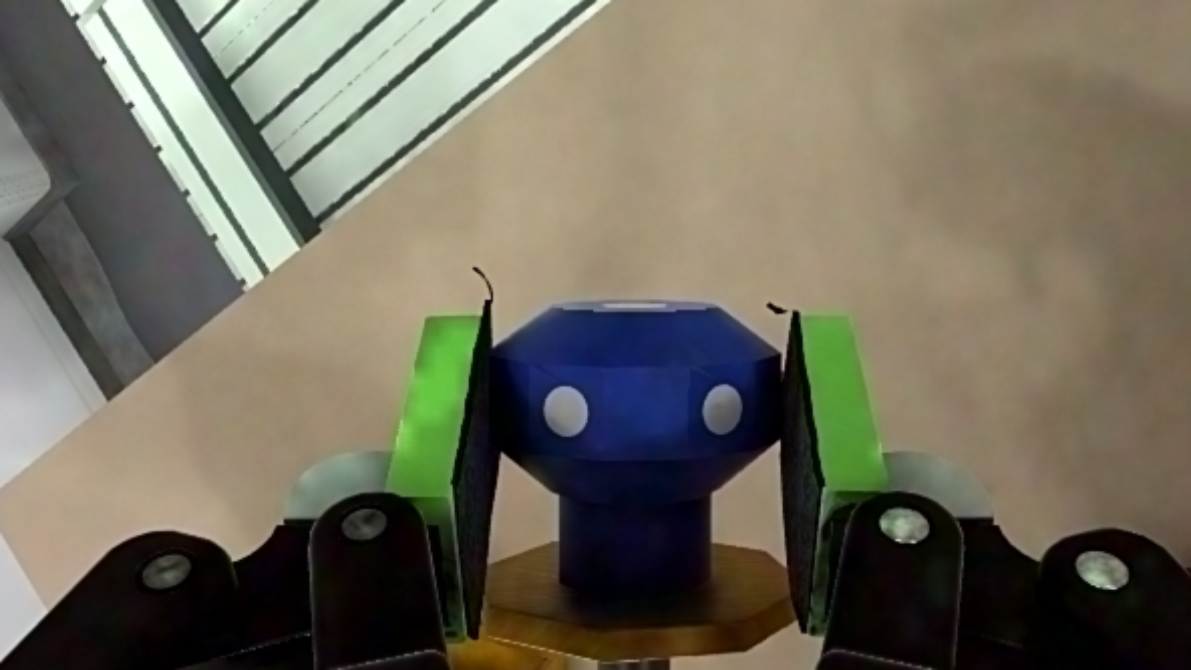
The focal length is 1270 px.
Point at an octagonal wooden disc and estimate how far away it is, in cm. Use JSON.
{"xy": [666, 626], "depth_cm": 15.0}
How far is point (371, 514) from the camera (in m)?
0.131
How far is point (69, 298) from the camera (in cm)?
191.8
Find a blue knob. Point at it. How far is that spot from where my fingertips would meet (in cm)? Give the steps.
Where the fingertips would meet: at (637, 365), depth ≈ 17.7 cm
Blue knob: at (678, 403), depth ≈ 15.2 cm
Forward = object depth - fingertip depth = 15.2 - 17.7 = -2.5 cm
Right of the fingertips ≈ 0.5 cm
Down from the fingertips ≈ 0.1 cm
Distance = sqrt(forward^2 + right^2 + down^2) = sqrt((-2.5)^2 + 0.5^2 + 0.1^2) = 2.6 cm
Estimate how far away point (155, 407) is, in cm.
53.2
